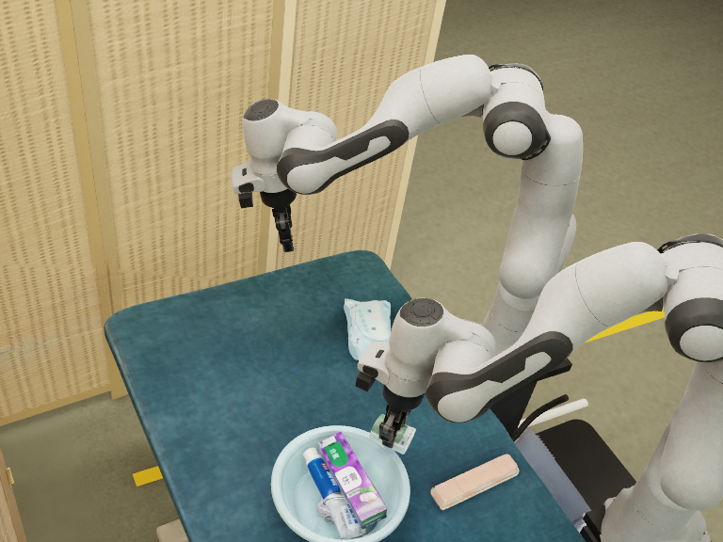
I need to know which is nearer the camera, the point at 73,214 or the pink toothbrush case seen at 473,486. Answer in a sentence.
The pink toothbrush case seen at 473,486 sits closer.

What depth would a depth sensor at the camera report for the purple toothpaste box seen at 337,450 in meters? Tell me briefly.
Depth: 1.66 metres.

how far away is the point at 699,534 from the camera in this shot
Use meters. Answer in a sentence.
I'd say 1.67 metres.

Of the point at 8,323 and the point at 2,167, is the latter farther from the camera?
Nope.

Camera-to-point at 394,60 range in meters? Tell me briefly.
Maybe 2.43 metres.

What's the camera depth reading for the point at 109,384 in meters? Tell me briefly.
About 2.64 metres.

